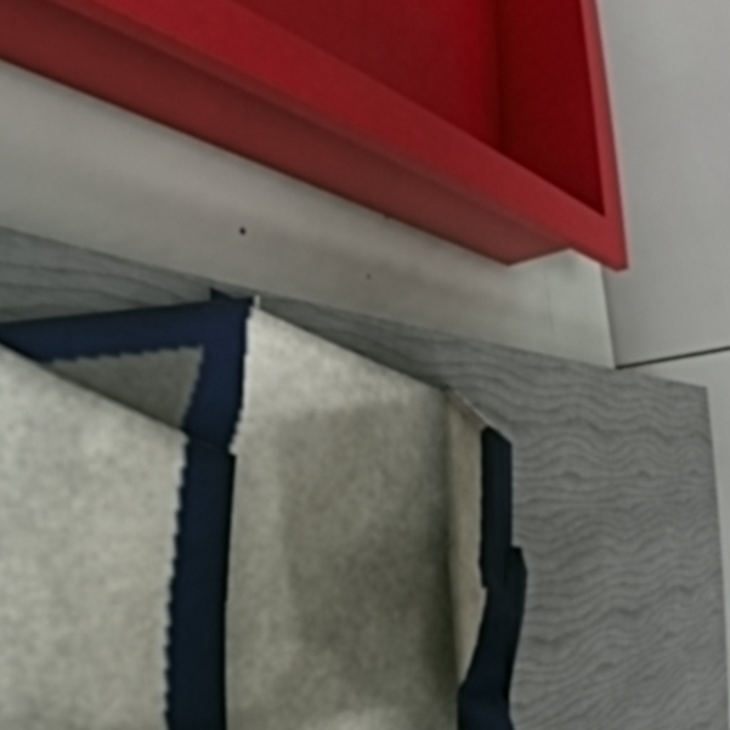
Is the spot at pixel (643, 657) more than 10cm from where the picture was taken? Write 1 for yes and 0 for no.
1
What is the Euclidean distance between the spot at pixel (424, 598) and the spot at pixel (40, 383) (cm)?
11.7cm
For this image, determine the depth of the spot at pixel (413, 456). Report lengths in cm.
19.9cm
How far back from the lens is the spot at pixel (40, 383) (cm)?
12.6cm
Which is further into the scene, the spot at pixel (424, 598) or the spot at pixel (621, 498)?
The spot at pixel (621, 498)
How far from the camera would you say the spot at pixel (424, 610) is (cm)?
18.9cm
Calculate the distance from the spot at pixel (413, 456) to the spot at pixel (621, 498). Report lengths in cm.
13.3cm
